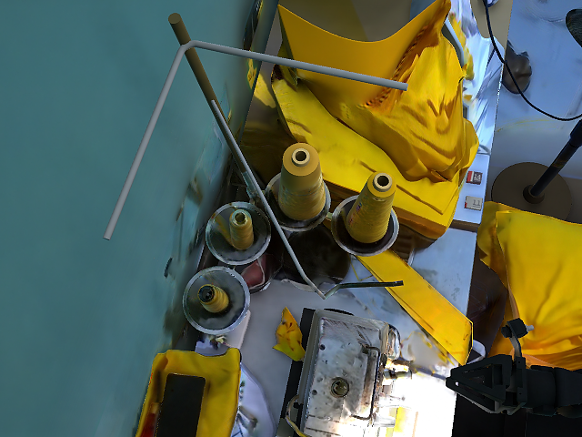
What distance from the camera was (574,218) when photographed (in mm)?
1845

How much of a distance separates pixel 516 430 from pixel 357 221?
93.8 centimetres

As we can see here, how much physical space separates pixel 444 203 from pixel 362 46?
320 mm

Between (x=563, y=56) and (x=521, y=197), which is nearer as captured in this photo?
(x=521, y=197)

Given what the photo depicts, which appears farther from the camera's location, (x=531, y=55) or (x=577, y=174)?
(x=531, y=55)

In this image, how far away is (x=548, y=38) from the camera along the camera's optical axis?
6.793ft

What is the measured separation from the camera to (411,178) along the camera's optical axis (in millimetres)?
1033

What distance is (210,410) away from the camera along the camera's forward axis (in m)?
0.97

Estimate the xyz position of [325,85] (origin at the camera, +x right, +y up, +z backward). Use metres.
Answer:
(0.064, 0.250, -1.050)

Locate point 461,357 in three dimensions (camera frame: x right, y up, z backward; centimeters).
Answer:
(32.3, -26.3, -105.9)

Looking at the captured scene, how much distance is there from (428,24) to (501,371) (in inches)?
25.50

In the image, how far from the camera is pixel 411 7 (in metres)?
1.31

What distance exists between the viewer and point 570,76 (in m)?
2.01

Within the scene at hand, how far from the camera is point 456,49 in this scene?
1.14m

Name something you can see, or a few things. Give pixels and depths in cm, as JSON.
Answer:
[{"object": "narrow yellow strip", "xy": [414, 294], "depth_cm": 110.3}, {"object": "yellow thread cone", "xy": [370, 208], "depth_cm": 87.5}, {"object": "yellow cloth", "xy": [218, 394], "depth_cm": 97.9}, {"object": "thread stand", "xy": [259, 224], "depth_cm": 104.7}]

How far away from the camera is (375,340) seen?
0.91 metres

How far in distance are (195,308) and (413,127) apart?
0.51 meters

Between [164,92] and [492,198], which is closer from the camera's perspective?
[164,92]
